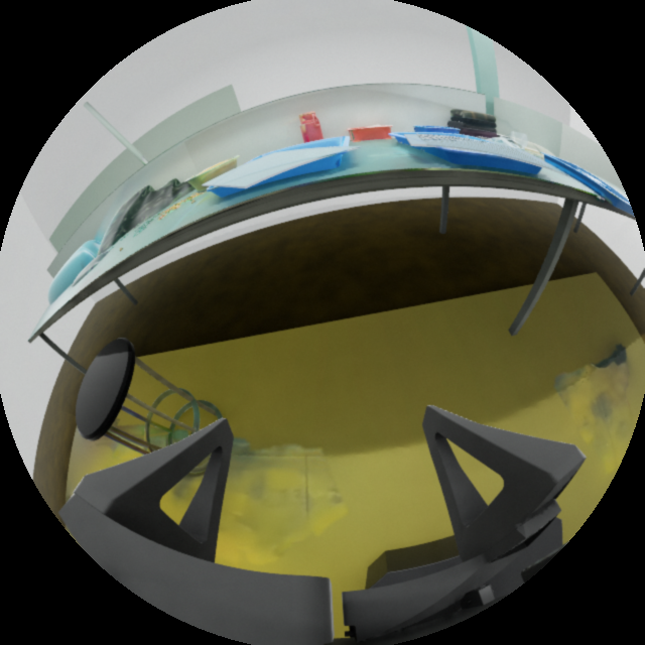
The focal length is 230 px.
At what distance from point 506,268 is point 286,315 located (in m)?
1.474

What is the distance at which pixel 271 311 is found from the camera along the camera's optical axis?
132.3cm

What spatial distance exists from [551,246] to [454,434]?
3.111 ft

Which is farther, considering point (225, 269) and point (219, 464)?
point (225, 269)

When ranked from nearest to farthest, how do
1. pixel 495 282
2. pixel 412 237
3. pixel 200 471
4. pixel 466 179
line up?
1. pixel 466 179
2. pixel 200 471
3. pixel 495 282
4. pixel 412 237

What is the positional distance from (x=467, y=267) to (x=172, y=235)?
150.3cm

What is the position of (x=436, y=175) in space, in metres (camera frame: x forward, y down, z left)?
(0.293, -0.246, -0.192)

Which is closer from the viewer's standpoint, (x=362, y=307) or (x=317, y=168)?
(x=317, y=168)

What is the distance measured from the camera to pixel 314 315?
122.8cm

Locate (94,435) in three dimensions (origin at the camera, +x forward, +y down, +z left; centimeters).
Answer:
(35.1, 32.3, 65.0)

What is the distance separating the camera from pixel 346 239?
1665 millimetres

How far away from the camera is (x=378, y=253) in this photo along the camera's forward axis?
1470 mm

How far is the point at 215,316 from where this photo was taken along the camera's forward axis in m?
1.420

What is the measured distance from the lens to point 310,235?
1822mm

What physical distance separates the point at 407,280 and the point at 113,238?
155.7 cm

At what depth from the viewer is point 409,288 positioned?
3.963 ft

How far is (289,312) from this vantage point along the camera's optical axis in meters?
1.284
